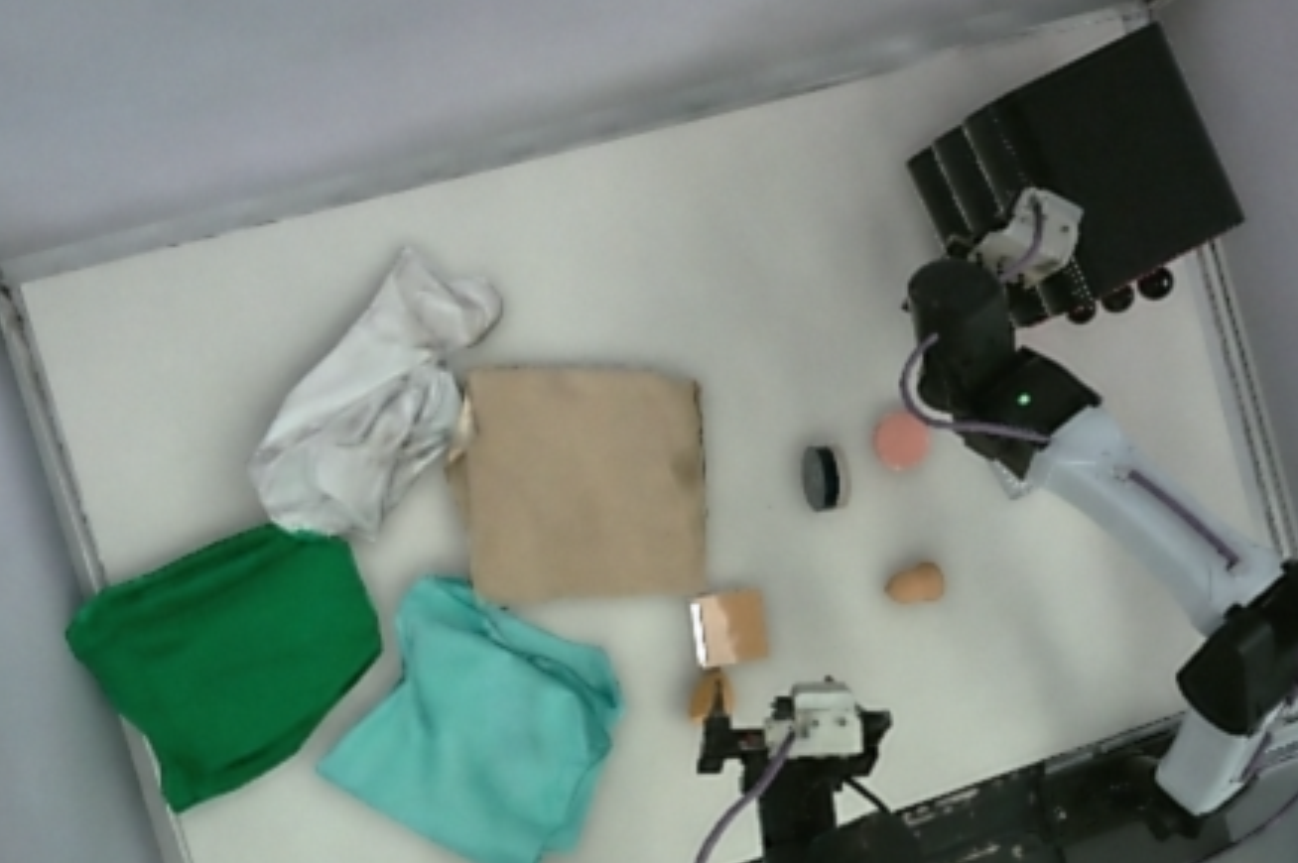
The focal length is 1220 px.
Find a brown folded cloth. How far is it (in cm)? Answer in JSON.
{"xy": [570, 492], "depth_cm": 113.3}
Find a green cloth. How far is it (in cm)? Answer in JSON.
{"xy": [266, 647], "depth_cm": 108.9}
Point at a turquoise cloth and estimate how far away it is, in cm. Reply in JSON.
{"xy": [519, 766], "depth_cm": 111.9}
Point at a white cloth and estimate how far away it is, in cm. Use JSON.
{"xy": [397, 376], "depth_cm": 110.3}
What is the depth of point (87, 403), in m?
1.08
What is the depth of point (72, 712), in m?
0.99
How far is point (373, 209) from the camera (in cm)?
112.1
